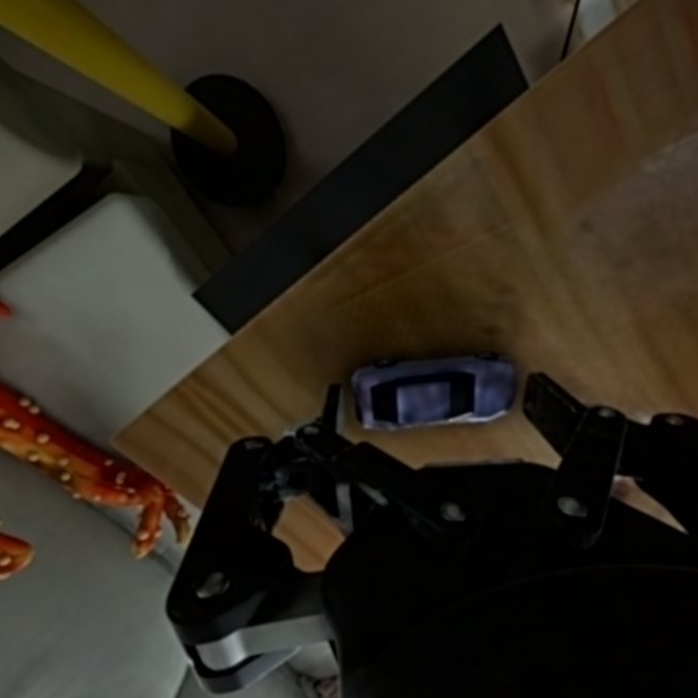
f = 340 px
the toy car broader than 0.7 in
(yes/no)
yes
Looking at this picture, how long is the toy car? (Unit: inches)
3.0
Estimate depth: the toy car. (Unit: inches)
5.9
